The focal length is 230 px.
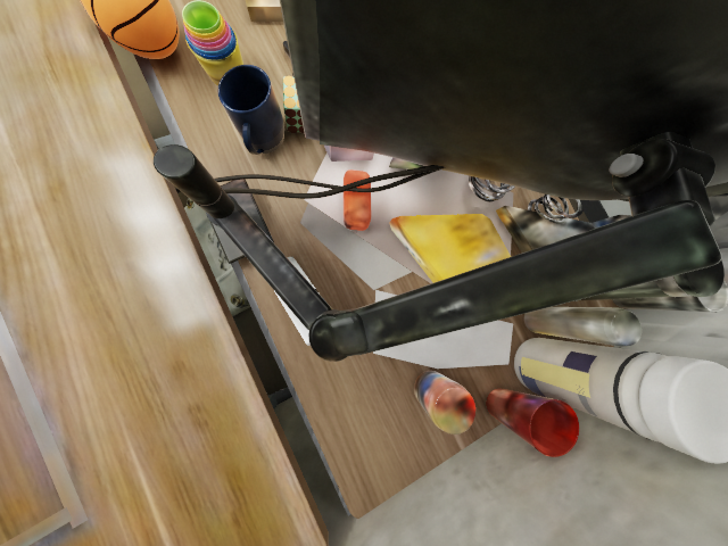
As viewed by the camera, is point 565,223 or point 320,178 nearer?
point 320,178

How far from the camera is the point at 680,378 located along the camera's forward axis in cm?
25.7

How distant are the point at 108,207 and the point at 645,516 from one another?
0.782 metres

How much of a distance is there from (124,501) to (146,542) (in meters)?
0.060

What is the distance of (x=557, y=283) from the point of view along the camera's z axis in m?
0.170

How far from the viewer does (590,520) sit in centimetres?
26.3

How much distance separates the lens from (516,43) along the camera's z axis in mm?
140

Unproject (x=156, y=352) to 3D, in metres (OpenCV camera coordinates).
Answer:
(-0.298, 0.113, 0.328)

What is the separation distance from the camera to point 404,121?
9.28 inches

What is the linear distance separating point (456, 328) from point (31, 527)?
0.572 m

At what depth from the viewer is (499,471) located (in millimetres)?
358

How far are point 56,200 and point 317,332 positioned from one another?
17.69 inches

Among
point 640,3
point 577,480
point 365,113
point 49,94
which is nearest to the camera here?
point 640,3

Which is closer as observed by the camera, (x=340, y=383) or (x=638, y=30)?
(x=638, y=30)

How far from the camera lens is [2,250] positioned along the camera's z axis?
318mm

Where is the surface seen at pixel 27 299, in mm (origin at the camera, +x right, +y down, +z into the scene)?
(-463, 37, 315)

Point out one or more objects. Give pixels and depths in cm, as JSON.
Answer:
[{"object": "dark blue mug", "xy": [263, 127], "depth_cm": 37.2}, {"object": "translucent container", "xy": [593, 323], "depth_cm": 34.5}, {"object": "red cup", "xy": [556, 432], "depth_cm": 36.5}]

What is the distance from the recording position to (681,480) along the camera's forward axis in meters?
0.261
